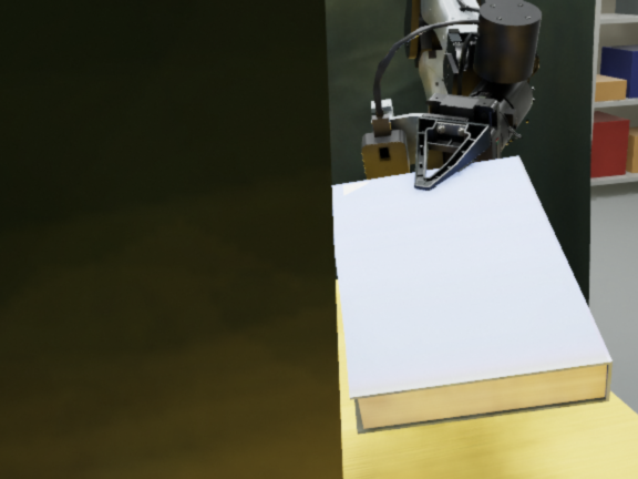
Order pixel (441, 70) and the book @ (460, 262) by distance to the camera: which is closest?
The book @ (460, 262)
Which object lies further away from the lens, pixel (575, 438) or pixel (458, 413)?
Pixel (575, 438)
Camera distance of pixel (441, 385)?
46.6 cm
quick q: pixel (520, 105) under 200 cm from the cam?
Yes
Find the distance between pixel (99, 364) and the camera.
27.8 cm
